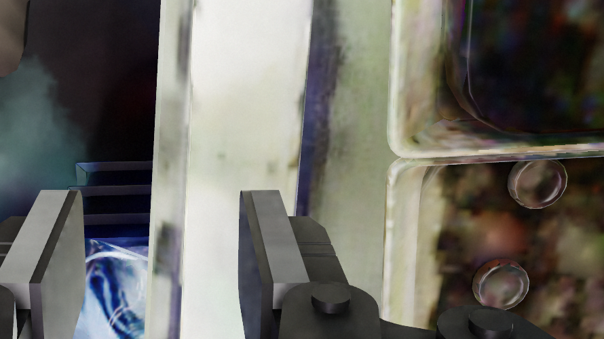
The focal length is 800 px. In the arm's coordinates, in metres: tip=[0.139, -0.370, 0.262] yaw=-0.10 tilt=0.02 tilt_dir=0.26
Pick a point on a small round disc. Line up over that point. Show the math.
Small round disc: at (552, 180)
Going straight down, the gripper lands at: (164, 54)
Offset right in the image: about 0.095 m
Offset up in the image: about -0.007 m
Image right, in the arm's axes = (cos(yaw), sin(yaw)) = (cos(-0.10), sin(-0.10)) = (0.995, -0.100)
Image up, in the arm's axes = (-sin(yaw), cos(yaw)) = (0.100, 0.995)
Move = offset right * image right + offset up * image up = 0.095 * (0.995, -0.100) + (-0.007) * (0.100, 0.995) = (0.094, -0.016) m
New position = tip + move = (0.139, -0.370) + (0.094, -0.016) = (0.233, -0.386) m
Distance to move = sqrt(0.094^2 + (-0.016)^2) = 0.095 m
Lined up to begin with (within 0.02 m)? 0.095 >= 0.02, so no
